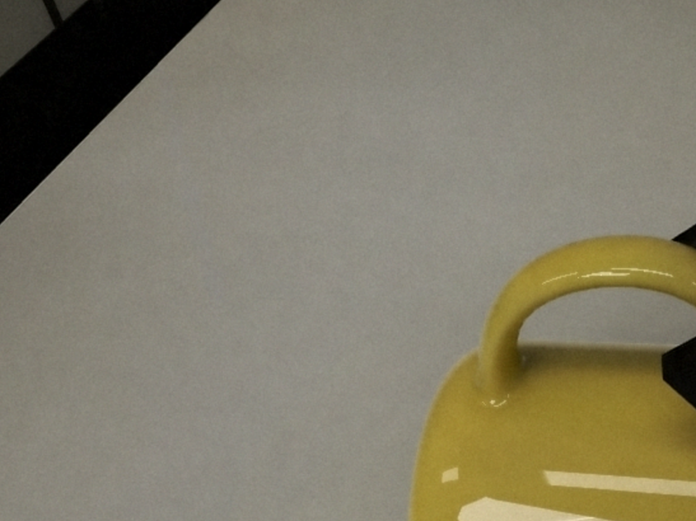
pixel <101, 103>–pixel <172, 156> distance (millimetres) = 641
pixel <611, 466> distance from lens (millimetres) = 177
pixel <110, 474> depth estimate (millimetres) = 332
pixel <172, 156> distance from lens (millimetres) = 521
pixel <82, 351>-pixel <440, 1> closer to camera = pixel <82, 351>
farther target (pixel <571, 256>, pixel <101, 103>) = pixel <101, 103>
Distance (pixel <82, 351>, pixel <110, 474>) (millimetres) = 78
